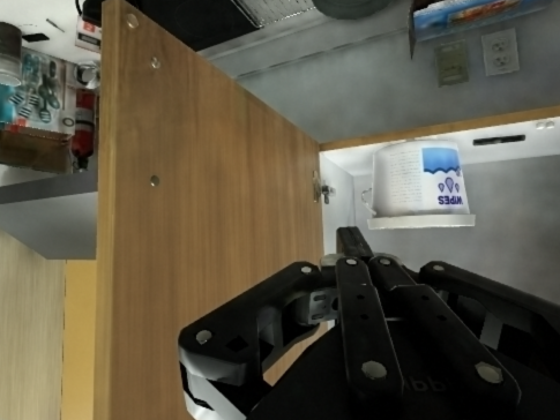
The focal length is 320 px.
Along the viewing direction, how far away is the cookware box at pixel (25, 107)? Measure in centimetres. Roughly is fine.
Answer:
108
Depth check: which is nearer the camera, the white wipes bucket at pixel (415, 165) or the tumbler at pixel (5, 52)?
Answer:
white wipes bucket
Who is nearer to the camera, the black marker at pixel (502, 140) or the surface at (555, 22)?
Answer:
black marker at pixel (502, 140)
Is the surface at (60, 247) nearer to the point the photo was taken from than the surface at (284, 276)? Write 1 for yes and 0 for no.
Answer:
0
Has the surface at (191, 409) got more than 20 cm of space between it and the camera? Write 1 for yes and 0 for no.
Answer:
0
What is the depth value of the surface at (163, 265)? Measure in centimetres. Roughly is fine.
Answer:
26
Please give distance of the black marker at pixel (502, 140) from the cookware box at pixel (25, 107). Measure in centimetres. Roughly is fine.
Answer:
139
